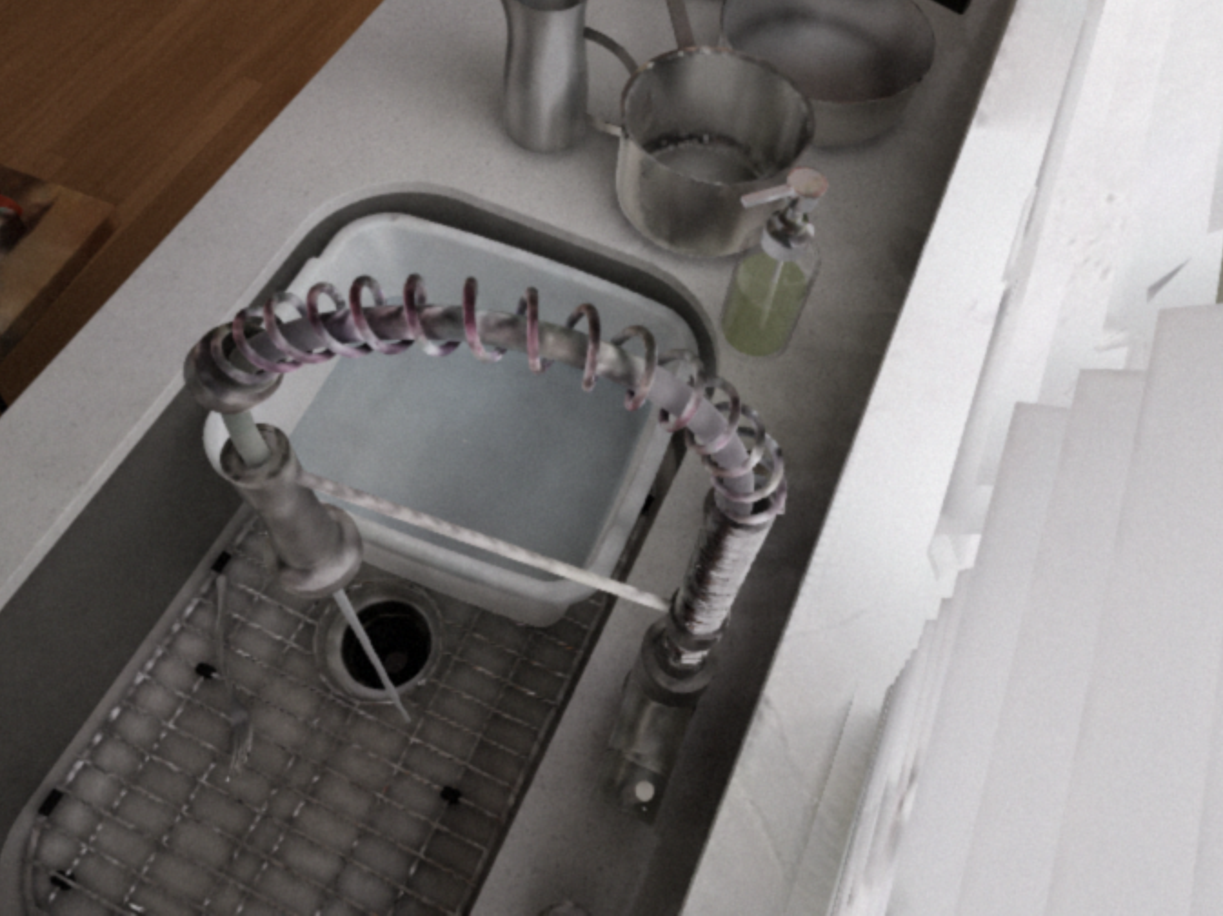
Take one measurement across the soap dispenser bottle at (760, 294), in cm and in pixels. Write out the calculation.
Real size: about 6.2 cm
Edges: (729, 284), (802, 309)
Size in pixels = sqrt((802 - 729)^2 + (309 - 284)^2) = 77 px
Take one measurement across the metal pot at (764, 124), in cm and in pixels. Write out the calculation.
Real size: about 19.4 cm
Edges: (668, 248), (741, 51)
Size in pixels = sqrt((741 - 668)^2 + (248 - 51)^2) = 210 px
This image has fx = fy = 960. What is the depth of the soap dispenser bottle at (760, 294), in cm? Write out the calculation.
Distance from the camera = focal length * real size / size in pixels = 960 * 6.2 / 77 = 77.3 cm
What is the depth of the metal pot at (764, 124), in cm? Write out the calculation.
Distance from the camera = focal length * real size / size in pixels = 960 * 19.4 / 210 = 88.7 cm
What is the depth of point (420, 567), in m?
0.846
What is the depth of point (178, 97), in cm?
220.8
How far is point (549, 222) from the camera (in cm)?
90.1
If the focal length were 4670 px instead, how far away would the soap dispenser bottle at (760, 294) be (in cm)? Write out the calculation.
Distance from the camera = focal length * real size / size in pixels = 4670 * 6.2 / 77 = 376.0 cm
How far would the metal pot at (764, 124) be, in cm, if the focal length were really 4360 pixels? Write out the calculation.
Distance from the camera = focal length * real size / size in pixels = 4360 * 19.4 / 210 = 402.8 cm
